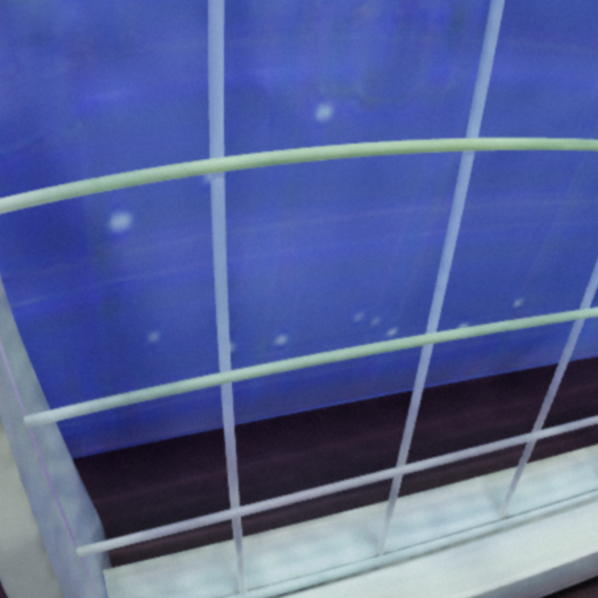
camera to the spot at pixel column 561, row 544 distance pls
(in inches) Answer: Maybe 8.7 inches.
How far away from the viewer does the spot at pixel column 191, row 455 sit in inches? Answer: Its depth is about 11.4 inches.
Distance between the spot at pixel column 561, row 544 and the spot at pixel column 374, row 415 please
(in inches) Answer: Approximately 4.6 inches.
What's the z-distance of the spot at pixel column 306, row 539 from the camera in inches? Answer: Roughly 8.8 inches.
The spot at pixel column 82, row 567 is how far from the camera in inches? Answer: Approximately 6.4 inches.
